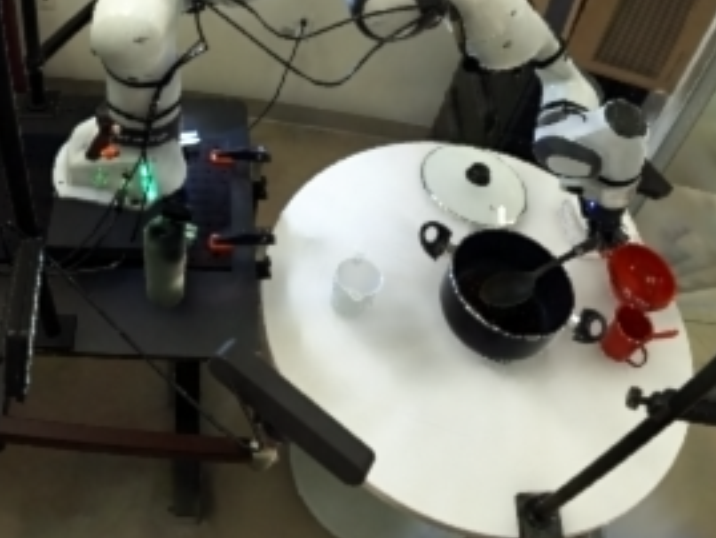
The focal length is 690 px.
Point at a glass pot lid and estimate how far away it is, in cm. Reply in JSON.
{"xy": [469, 182], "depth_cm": 142.3}
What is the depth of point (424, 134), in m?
2.621
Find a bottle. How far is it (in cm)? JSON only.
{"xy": [158, 241], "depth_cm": 93.5}
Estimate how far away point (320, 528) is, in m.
1.691
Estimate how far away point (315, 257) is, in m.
1.289
